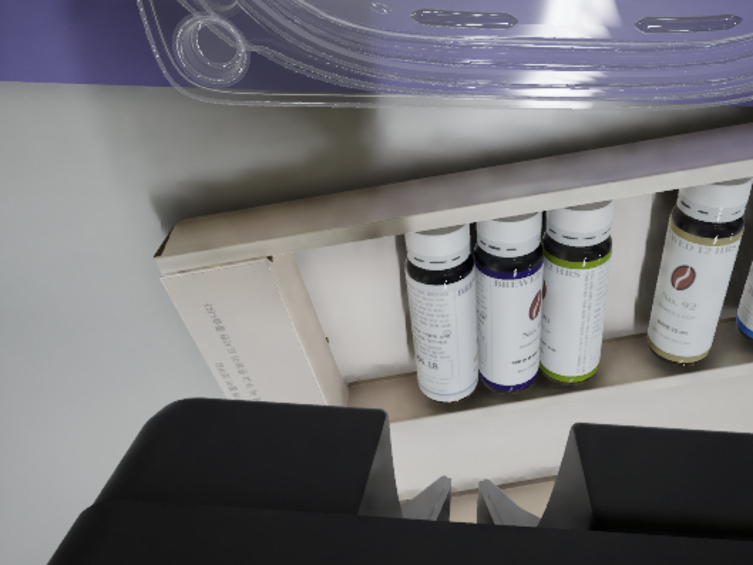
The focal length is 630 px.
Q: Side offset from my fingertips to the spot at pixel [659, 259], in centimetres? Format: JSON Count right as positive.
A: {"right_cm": 7.0}
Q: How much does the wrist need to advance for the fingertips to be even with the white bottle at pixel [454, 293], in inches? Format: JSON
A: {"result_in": 2.7}
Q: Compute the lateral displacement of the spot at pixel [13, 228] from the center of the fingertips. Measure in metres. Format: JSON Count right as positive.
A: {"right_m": -0.155}
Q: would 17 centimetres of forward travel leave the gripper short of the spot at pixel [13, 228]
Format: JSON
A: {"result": false}
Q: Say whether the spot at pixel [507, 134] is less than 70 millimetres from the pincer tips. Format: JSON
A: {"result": false}
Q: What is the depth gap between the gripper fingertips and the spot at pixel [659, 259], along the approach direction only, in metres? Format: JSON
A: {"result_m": 0.103}
